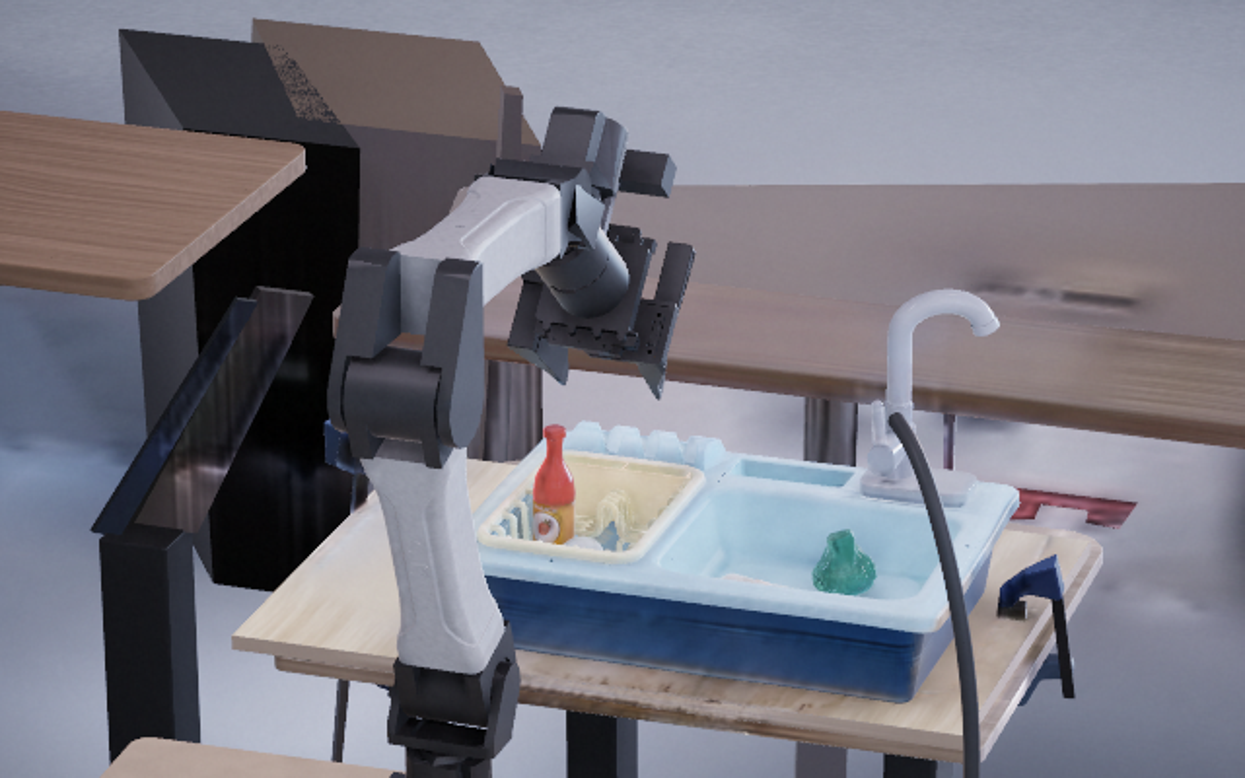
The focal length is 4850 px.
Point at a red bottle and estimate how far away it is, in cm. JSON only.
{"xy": [545, 524], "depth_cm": 378.3}
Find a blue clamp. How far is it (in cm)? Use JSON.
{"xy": [1045, 572], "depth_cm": 377.3}
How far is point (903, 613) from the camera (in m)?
3.61
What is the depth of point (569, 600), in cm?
370.6
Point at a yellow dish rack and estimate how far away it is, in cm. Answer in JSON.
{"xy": [607, 489], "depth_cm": 385.0}
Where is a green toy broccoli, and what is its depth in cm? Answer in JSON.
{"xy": [849, 565], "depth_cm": 374.5}
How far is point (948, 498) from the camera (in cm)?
378.4
